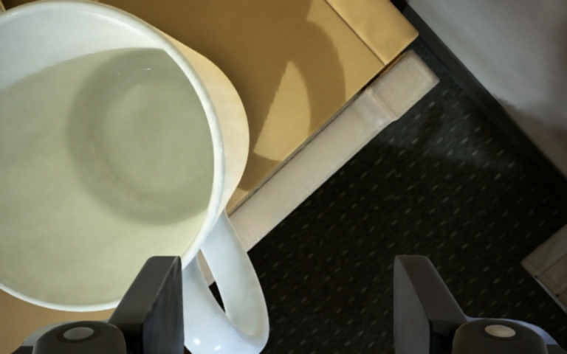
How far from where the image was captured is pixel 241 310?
233 mm

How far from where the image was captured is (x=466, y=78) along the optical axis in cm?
90.0

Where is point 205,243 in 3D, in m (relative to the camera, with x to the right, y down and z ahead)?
(-0.031, 0.027, 0.258)

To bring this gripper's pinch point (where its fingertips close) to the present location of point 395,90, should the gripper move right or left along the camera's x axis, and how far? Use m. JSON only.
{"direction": "right", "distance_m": 0.050}

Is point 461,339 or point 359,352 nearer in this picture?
point 461,339

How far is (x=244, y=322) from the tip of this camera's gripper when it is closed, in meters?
0.096

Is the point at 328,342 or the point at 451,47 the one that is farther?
the point at 328,342

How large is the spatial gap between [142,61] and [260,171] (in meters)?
0.069

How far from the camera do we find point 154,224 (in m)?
0.272

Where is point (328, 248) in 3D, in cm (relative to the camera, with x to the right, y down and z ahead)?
(7.3, 11.6, 103.0)

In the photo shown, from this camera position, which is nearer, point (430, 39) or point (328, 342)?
point (430, 39)

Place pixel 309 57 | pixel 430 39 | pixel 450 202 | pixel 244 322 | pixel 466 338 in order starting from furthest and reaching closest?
pixel 450 202 → pixel 430 39 → pixel 309 57 → pixel 244 322 → pixel 466 338

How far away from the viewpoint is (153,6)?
277mm

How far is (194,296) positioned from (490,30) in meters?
0.505

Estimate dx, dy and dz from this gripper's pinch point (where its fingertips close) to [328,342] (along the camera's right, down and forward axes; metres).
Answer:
(0.074, 0.246, 0.917)

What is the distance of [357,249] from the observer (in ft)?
3.364

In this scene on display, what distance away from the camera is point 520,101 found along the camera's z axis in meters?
0.742

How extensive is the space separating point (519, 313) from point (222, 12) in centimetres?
88.4

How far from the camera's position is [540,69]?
0.573m

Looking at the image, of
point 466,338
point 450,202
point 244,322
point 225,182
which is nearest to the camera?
point 466,338

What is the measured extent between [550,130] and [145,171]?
58.0 centimetres

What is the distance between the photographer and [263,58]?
0.275m

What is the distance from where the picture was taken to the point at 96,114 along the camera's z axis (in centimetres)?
27.7

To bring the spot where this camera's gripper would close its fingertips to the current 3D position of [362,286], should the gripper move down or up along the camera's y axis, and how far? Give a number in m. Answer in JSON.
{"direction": "down", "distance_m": 0.151}

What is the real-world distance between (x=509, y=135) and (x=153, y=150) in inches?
31.16

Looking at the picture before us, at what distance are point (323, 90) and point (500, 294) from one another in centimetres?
83.4

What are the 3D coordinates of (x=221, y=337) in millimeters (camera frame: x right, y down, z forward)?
(-19, 49, 194)
